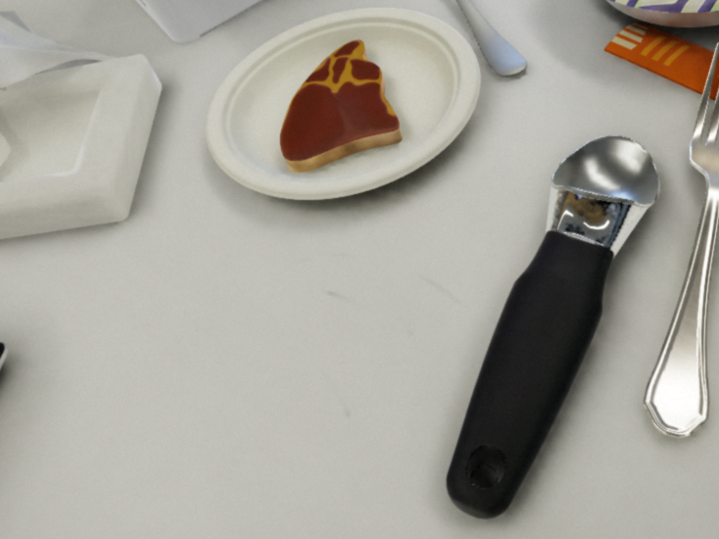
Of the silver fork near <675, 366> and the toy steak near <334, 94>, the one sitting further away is the toy steak.
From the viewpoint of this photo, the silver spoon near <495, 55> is 38.6 cm away.
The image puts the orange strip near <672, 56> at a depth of 35.2 cm.
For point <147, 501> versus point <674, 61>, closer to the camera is point <147, 501>.
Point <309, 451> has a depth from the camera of 27.7 cm.
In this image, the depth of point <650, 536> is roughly 23.2 cm.
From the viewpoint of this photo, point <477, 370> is 28.1 cm away.
